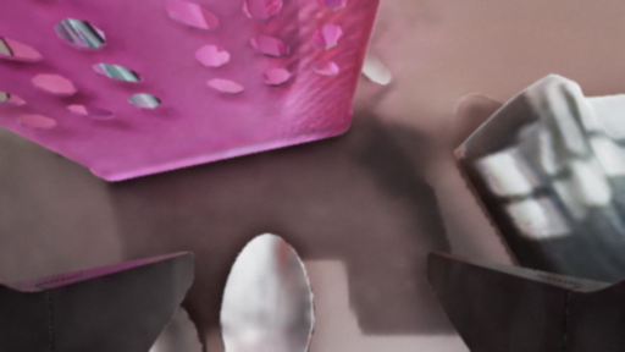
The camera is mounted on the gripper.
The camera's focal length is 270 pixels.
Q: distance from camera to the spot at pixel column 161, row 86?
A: Its depth is about 0.086 meters.
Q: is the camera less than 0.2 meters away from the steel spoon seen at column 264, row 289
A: yes
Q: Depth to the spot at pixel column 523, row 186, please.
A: I'd say 0.108 meters.
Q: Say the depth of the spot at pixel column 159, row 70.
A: It's about 0.080 meters away.
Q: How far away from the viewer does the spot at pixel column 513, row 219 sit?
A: Estimated at 0.117 meters.
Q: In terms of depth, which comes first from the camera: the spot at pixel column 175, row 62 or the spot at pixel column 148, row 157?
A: The nearer one is the spot at pixel column 175, row 62.
